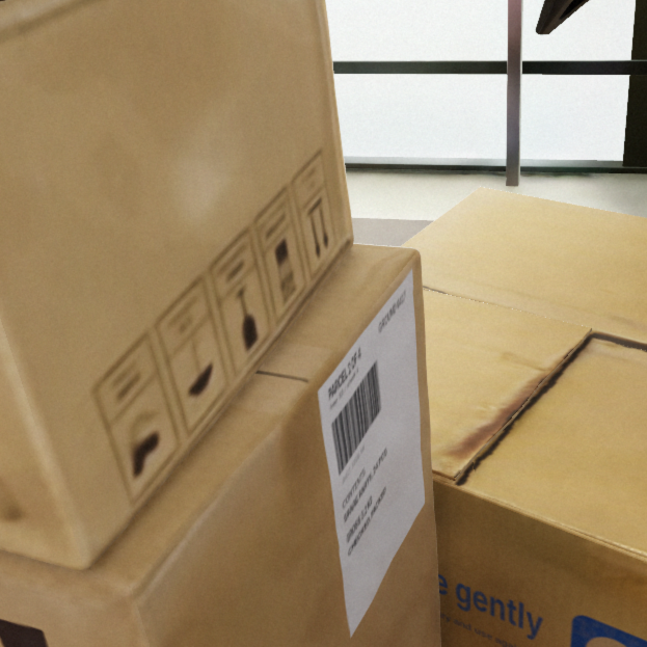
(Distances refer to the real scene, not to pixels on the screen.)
Estimate the distance that separates pixel (238,75) and pixel (399,637). Reply in plain English.
Answer: Measured point to point, pixel (238,75) and pixel (399,637) are 0.325 m apart.
Pixel (324,178) and pixel (239,290): which is further from the camera? Reply in plain English.
Answer: Looking at pixel (324,178) and pixel (239,290), the one further back is pixel (324,178).
From the camera, how far is pixel (274,574)? Reply in plain English.
Answer: From the viewpoint of this photo, pixel (274,574) is 0.398 m away.
Depth to pixel (151,291), please. Reply in plain English.
Answer: The camera is separated from pixel (151,291) by 0.336 m.
How far away from the viewer does pixel (75,463) sit? Reply in plain English.
Answer: Looking through the camera, pixel (75,463) is about 0.306 m away.
